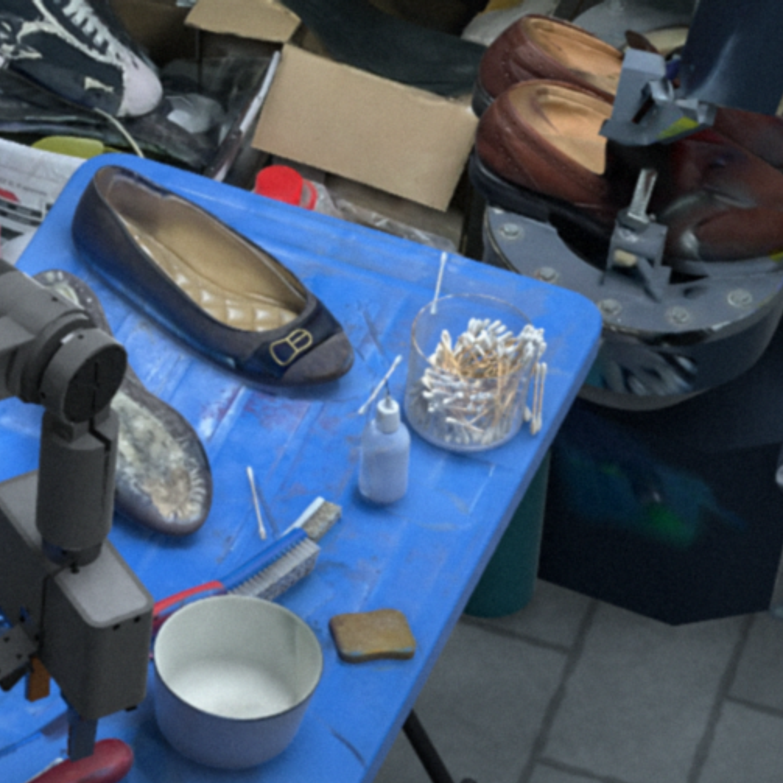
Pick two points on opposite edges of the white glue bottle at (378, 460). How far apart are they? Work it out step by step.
Actual size ≈ 3.5 cm
Opposite edges: (359, 459), (409, 462)
Size in the image = √((409 − 359)² + (462 − 459)²) = 50 px
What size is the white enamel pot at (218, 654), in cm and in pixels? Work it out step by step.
Actual size ≈ 12.0 cm
Opposite edges: (238, 594), (238, 767)
Size in the image = 767 − 594 = 173 px
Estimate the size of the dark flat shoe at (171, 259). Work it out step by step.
Actual size ≈ 24.5 cm
Opposite edges: (80, 194), (339, 379)
Size in the image = √((339 − 80)² + (379 − 194)²) = 318 px
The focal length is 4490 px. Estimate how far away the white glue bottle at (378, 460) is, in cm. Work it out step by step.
Distance from the camera = focal length × actual size / size in the image = 4490 × 3.5 / 50 = 314.3 cm
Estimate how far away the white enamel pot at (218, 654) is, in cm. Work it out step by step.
Distance from the camera = focal length × actual size / size in the image = 4490 × 12.0 / 173 = 311.4 cm
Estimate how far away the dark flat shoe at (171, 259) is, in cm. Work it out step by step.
Distance from the camera = focal length × actual size / size in the image = 4490 × 24.5 / 318 = 345.9 cm
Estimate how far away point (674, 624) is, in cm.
380.3
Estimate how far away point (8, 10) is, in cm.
376.1
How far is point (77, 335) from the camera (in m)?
2.629
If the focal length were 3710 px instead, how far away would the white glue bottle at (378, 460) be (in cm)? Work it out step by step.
Distance from the camera = focal length × actual size / size in the image = 3710 × 3.5 / 50 = 259.7 cm
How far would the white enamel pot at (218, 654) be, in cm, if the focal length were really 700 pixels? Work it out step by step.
Distance from the camera = focal length × actual size / size in the image = 700 × 12.0 / 173 = 48.6 cm
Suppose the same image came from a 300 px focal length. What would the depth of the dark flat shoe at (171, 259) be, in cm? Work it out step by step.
Distance from the camera = focal length × actual size / size in the image = 300 × 24.5 / 318 = 23.1 cm
